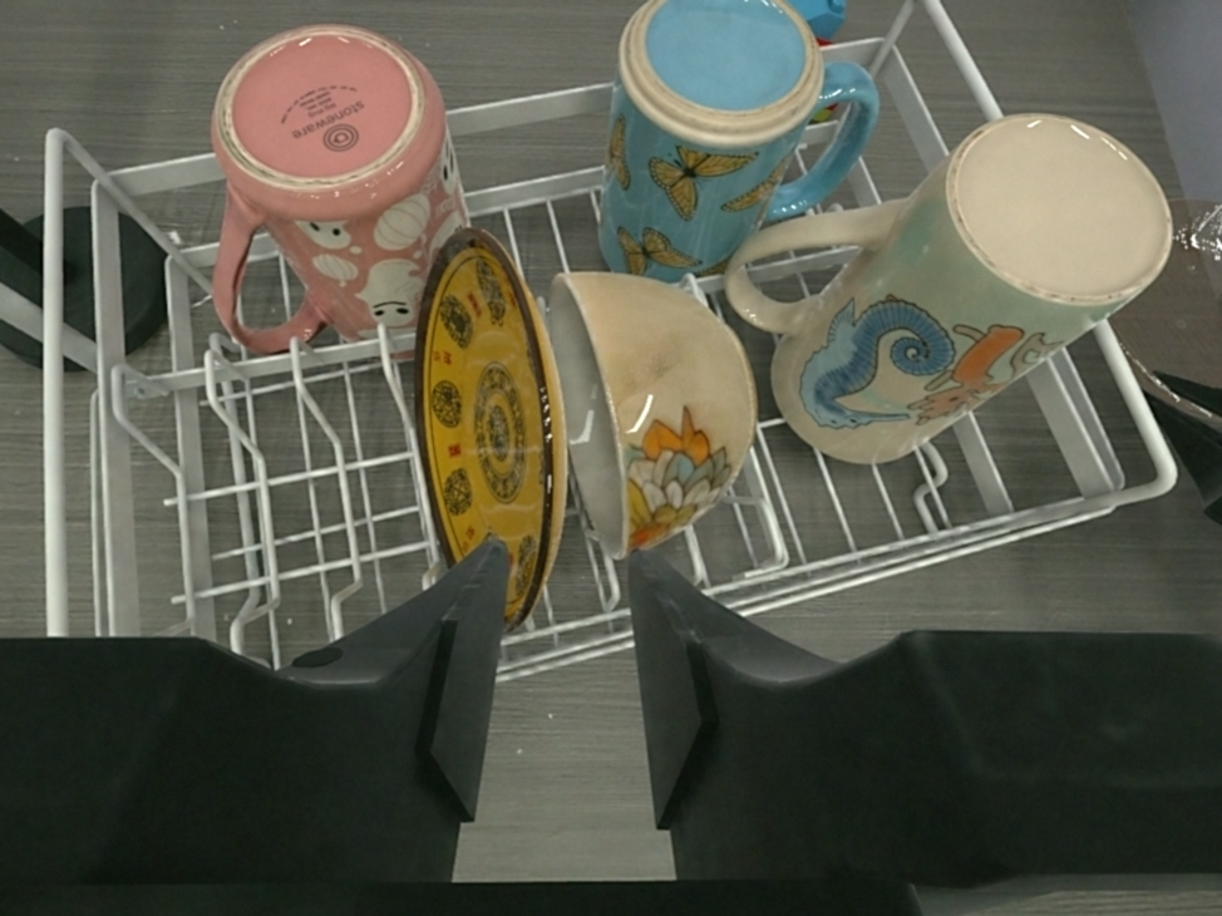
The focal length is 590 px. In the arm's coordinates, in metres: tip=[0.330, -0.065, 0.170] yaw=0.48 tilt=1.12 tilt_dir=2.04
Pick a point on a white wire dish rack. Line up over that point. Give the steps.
White wire dish rack: pixel (103, 208)
Going straight down, the gripper lands at: (561, 597)
Gap right in the picture ≈ -0.211 m
Gap up in the picture ≈ 0.166 m
Picture right, in the arm's axes = (cos(yaw), sin(yaw)) = (cos(0.48), sin(0.48)) = (0.887, 0.462)
Picture up, in the arm's axes = (-sin(yaw), cos(yaw)) = (-0.462, 0.887)
Move = gap right · picture right + gap up · picture up = -0.211 · (0.887, 0.462) + 0.166 · (-0.462, 0.887) = (-0.264, 0.050) m
Target = tip + move = (0.330, -0.065) + (-0.264, 0.050) = (0.066, -0.015) m
Distance to move = √((-0.264)² + 0.050²) = 0.269 m
Lined up already (within 0.02 m)? 0.269 ≥ 0.02, so no
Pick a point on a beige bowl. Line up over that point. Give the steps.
Beige bowl: pixel (663, 399)
Going straight down, the gripper lands at: (561, 597)
Gap right in the picture ≈ 0.031 m
Gap up in the picture ≈ 0.050 m
Picture right, in the arm's axes = (cos(yaw), sin(yaw)) = (cos(0.48), sin(0.48)) = (0.887, 0.462)
Picture up, in the arm's axes = (-sin(yaw), cos(yaw)) = (-0.462, 0.887)
Move = gap right · picture right + gap up · picture up = 0.031 · (0.887, 0.462) + 0.050 · (-0.462, 0.887) = (0.004, 0.059) m
Target = tip + move = (0.330, -0.065) + (0.004, 0.059) = (0.334, -0.006) m
Distance to move = √(0.004² + 0.059²) = 0.059 m
Lined up already (within 0.02 m)? 0.059 ≥ 0.02, so no
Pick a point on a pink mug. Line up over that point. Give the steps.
Pink mug: pixel (299, 117)
Going straight down, the gripper lands at: (561, 597)
Gap right in the picture ≈ -0.100 m
Gap up in the picture ≈ 0.164 m
Picture right, in the arm's axes = (cos(yaw), sin(yaw)) = (cos(0.48), sin(0.48)) = (0.887, 0.462)
Picture up, in the arm's axes = (-sin(yaw), cos(yaw)) = (-0.462, 0.887)
Move = gap right · picture right + gap up · picture up = -0.100 · (0.887, 0.462) + 0.164 · (-0.462, 0.887) = (-0.164, 0.099) m
Target = tip + move = (0.330, -0.065) + (-0.164, 0.099) = (0.166, 0.034) m
Distance to move = √((-0.164)² + 0.099²) = 0.192 m
Lined up already (within 0.02 m)? 0.192 ≥ 0.02, so no
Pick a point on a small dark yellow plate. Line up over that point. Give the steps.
Small dark yellow plate: pixel (488, 410)
Going straight down, the gripper lands at: (561, 597)
Gap right in the picture ≈ -0.031 m
Gap up in the picture ≈ 0.068 m
Picture right, in the arm's axes = (cos(yaw), sin(yaw)) = (cos(0.48), sin(0.48)) = (0.887, 0.462)
Picture up, in the arm's axes = (-sin(yaw), cos(yaw)) = (-0.462, 0.887)
Move = gap right · picture right + gap up · picture up = -0.031 · (0.887, 0.462) + 0.068 · (-0.462, 0.887) = (-0.059, 0.046) m
Target = tip + move = (0.330, -0.065) + (-0.059, 0.046) = (0.271, -0.019) m
Distance to move = √((-0.059)² + 0.046²) = 0.075 m
Lined up already (within 0.02 m)? 0.075 ≥ 0.02, so no
